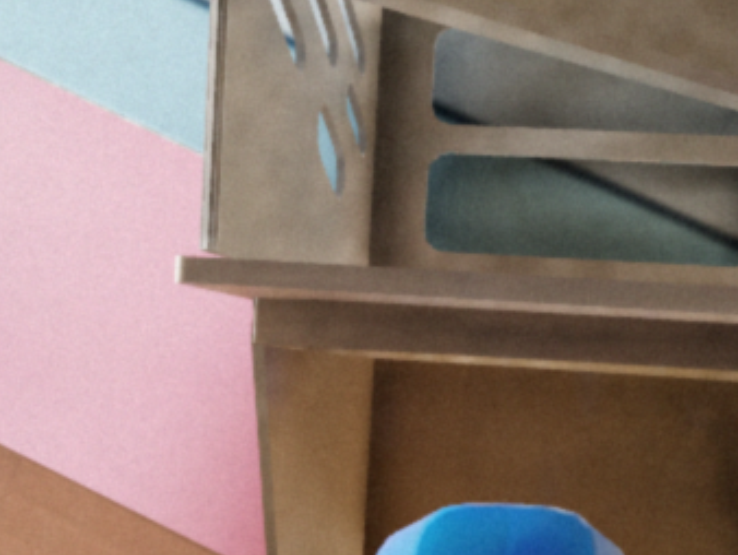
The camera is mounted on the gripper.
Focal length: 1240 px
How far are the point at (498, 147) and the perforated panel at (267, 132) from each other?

7.6 cm

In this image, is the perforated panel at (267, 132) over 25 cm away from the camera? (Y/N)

N

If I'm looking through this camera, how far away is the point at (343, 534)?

21.9 cm

